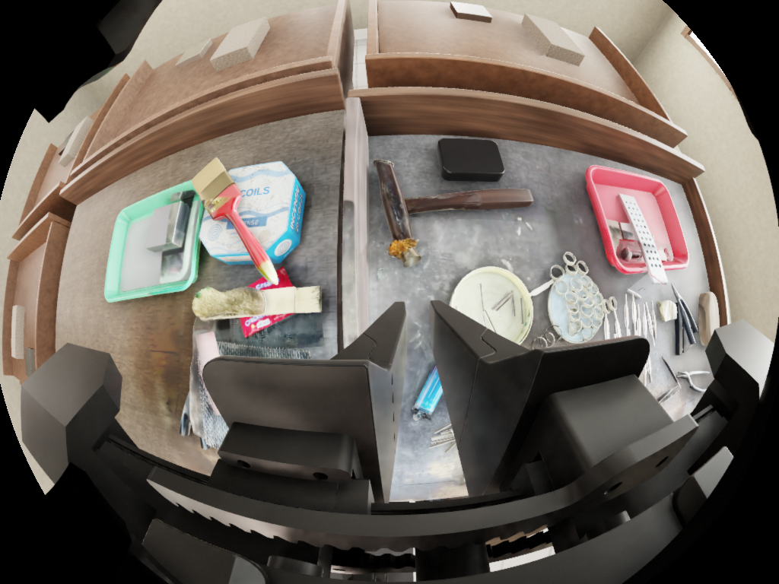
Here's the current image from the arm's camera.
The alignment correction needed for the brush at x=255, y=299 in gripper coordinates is 16cm to the left and 7cm down.
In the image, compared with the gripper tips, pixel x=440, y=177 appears higher.
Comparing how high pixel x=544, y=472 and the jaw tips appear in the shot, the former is lower.
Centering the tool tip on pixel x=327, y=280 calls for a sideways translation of 9cm to the left.
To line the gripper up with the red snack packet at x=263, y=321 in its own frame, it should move 16cm to the left and 10cm down.
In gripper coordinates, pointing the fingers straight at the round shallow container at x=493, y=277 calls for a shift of 12cm to the right and 7cm down.
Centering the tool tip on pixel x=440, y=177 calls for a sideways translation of 6cm to the right.
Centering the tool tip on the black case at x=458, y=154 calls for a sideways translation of 8cm to the right.
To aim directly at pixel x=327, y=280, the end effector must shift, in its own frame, down.
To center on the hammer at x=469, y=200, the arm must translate right.
